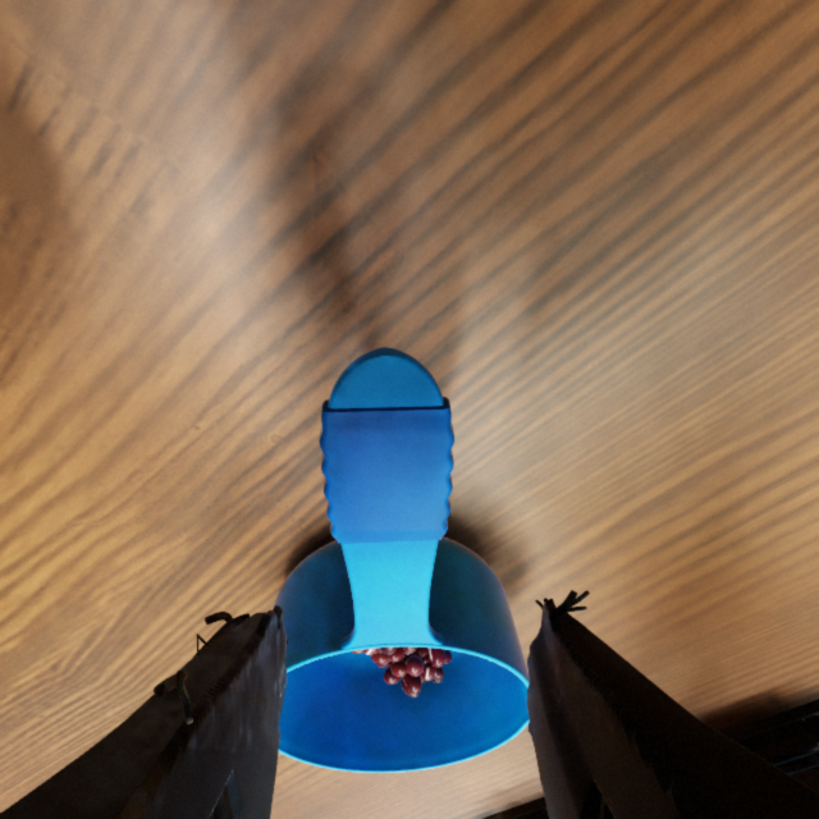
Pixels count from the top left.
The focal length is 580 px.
Operator: depth from camera for point column 561, row 239
Robot: Approximately 0.13 metres
Operator: Point column 561, row 239 left of the gripper? Reply YES or NO.
Robot: NO
Operator: Is the robot's tool lined up with point column 289, row 123, allowing 0.05 metres of error? Reply YES or NO.
Robot: NO
Operator: fingertips to point column 745, row 156 under 0.2 metres? Reply YES or NO.
Robot: YES
Operator: What's the camera's distance to point column 289, row 123?
Robot: Approximately 0.12 metres
Operator: Based on the hand-eye camera, up or down to aim at point column 561, row 239?
Robot: Up
